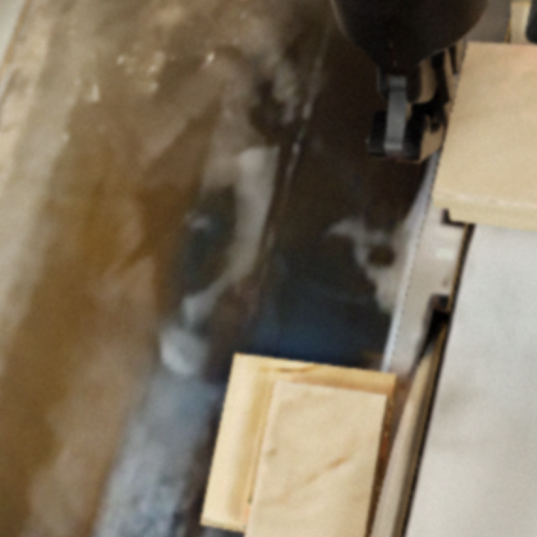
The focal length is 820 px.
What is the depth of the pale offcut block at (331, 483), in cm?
43.7
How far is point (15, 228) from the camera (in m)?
0.577
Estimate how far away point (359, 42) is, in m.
0.382
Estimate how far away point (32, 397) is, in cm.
53.5
